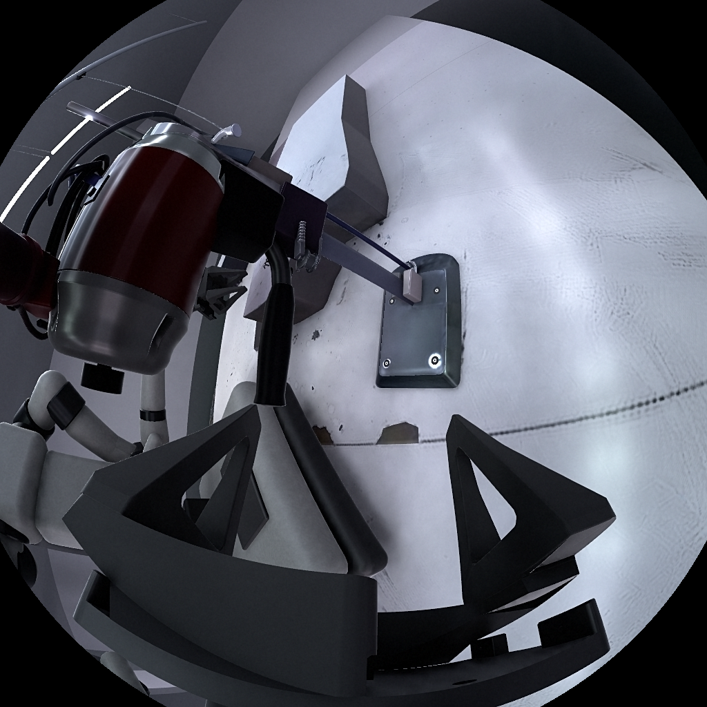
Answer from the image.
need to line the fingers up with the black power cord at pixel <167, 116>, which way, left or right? left
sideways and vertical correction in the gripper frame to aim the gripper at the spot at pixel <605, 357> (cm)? 31.5 to the right, then 4.0 down
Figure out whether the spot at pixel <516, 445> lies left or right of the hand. right
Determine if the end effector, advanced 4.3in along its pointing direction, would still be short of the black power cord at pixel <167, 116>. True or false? true
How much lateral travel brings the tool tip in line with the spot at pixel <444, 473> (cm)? 13.5 to the right
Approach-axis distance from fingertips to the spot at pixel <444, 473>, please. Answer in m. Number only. 0.166
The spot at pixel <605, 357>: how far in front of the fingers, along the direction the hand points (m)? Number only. 0.139
